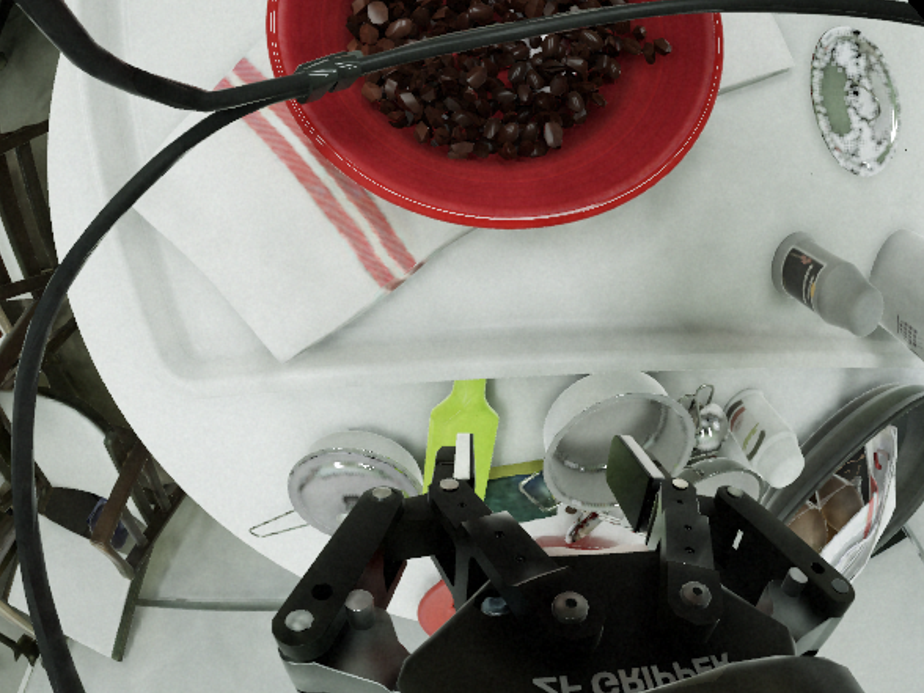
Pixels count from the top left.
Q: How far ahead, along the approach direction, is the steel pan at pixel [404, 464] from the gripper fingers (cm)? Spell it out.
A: Ten centimetres
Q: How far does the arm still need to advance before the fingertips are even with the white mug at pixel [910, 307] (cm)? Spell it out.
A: Three centimetres
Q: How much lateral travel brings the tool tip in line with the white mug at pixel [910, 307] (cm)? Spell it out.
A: Right by twenty-seven centimetres
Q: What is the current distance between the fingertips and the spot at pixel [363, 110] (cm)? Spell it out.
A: Sixteen centimetres
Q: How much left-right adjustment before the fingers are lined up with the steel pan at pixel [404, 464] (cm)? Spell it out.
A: Left by seven centimetres
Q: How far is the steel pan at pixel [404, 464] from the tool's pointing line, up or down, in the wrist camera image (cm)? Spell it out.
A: Down by six centimetres
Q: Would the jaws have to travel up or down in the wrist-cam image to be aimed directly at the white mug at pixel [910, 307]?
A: Up
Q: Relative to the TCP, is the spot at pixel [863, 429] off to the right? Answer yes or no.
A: Yes
